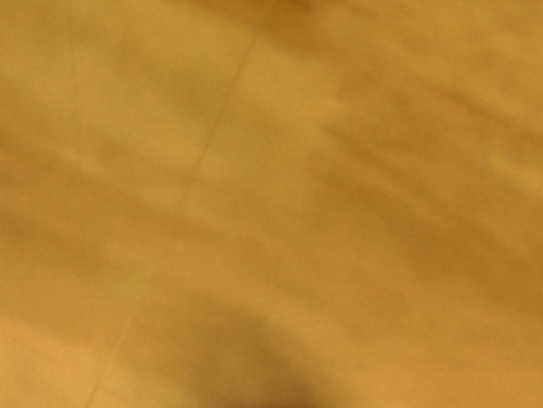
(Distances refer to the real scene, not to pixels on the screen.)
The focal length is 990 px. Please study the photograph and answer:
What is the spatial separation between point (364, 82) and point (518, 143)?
3.5 centimetres

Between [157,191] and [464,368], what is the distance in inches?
3.08

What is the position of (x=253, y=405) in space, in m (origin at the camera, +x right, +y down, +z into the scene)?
(-0.004, 0.045, 0.218)

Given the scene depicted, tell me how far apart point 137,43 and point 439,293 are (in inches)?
3.31

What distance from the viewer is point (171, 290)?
0.699 feet

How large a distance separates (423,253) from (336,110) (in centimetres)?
3.6

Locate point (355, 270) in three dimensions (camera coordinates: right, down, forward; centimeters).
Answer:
(1.8, 1.5, 21.4)

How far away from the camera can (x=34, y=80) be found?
20.5 cm

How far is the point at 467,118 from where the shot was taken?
0.690ft

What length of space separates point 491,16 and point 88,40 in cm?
8.3

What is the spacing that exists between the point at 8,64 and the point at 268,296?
0.241 ft

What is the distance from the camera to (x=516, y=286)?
216 millimetres

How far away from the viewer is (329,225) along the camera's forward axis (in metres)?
0.212

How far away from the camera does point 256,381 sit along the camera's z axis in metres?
0.217

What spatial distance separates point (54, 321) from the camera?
0.699 feet

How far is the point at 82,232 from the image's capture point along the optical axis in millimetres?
210

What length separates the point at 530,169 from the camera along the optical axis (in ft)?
0.697

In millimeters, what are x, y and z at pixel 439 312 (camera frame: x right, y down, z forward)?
(37, 24, 217)
